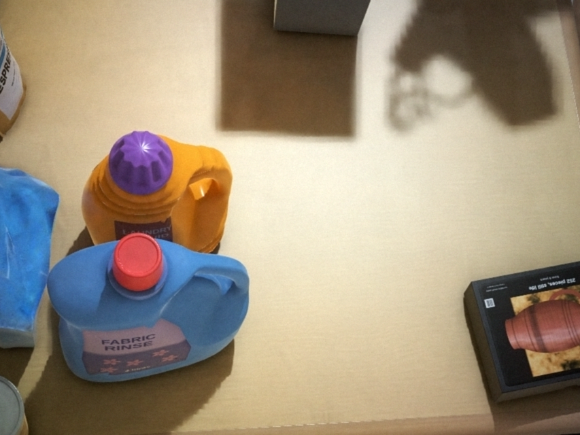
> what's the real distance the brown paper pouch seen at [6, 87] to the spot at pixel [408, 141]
0.52 m
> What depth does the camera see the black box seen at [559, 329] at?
1.89 m
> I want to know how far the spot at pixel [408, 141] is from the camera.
2.03 m
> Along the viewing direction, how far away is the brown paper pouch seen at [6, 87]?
1.92 m
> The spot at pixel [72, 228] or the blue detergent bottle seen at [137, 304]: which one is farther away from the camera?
the spot at pixel [72, 228]
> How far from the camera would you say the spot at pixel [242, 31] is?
2.06 m
